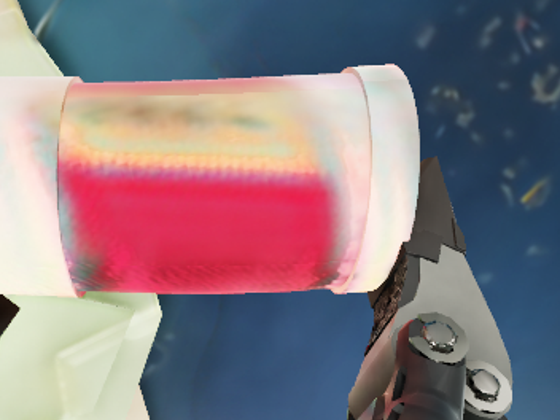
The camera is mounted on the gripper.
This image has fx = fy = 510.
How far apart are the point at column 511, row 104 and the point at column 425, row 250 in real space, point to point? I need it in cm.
13.0

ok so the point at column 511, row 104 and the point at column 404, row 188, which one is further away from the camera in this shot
point at column 511, row 104

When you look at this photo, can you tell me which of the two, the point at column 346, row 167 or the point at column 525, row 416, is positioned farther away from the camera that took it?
point at column 525, row 416

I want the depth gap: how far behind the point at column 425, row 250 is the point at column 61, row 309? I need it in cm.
8.0

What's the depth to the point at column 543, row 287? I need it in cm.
23.4

